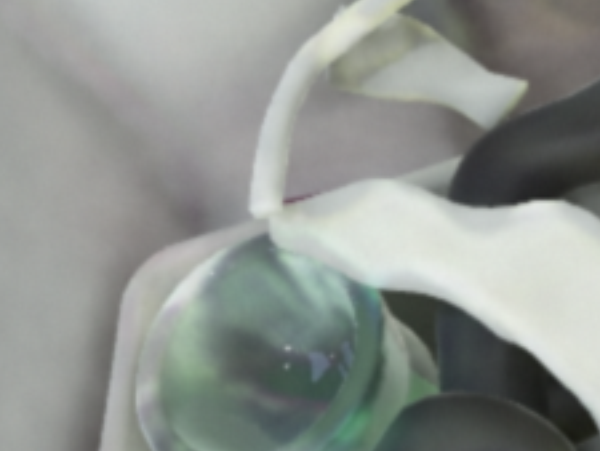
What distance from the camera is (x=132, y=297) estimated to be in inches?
5.92

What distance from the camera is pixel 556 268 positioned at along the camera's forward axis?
0.370 feet

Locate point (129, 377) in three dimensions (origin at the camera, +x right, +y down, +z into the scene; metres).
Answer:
(-0.024, 0.021, 0.142)

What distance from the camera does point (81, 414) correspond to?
0.140 m

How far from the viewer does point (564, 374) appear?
11.0 cm

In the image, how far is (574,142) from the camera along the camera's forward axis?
0.125m

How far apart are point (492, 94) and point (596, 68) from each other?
0.096 feet

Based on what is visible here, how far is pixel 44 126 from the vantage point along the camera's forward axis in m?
0.151

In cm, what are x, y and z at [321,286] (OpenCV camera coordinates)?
(0.3, 0.8, 13.3)

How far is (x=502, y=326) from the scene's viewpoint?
0.374 ft

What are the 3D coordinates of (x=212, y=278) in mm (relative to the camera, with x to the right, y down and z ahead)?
(-12, 7, 135)

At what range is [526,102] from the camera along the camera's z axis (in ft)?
0.525

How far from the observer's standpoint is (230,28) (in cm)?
15.5
